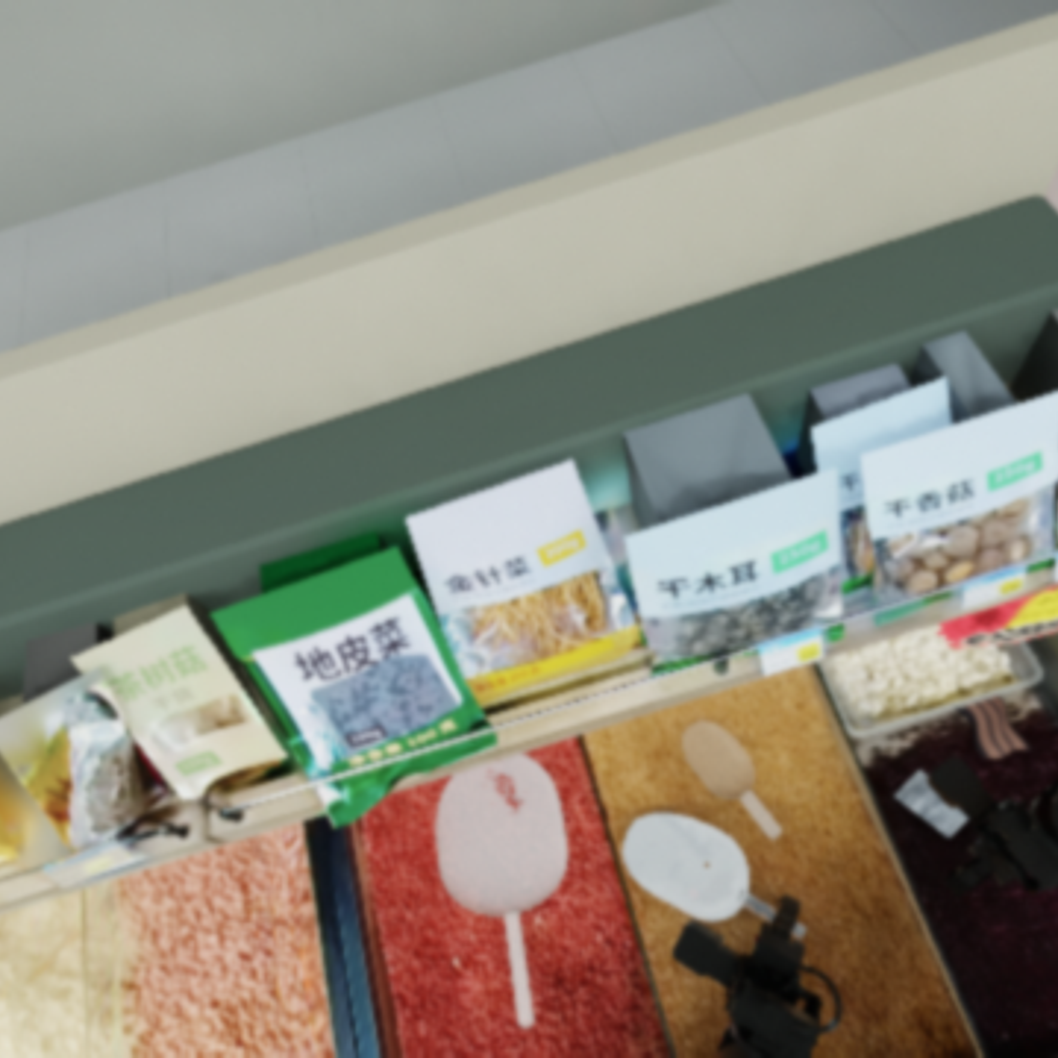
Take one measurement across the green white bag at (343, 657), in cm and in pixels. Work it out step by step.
True span ≈ 21.8 cm
Edges: (304, 579), (393, 756)
Span in the image = √((393 − 304)² + (756 − 579)²) = 198 px
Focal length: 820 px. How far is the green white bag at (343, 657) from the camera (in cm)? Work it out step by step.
Depth = focal length × true span / span in the image = 820 × 21.8 / 198 = 90.3 cm
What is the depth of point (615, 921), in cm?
123.1
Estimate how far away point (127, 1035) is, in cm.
127.9
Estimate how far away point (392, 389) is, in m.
0.96
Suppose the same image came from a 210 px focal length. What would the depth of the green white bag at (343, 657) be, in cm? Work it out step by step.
Depth = focal length × true span / span in the image = 210 × 21.8 / 198 = 23.1 cm
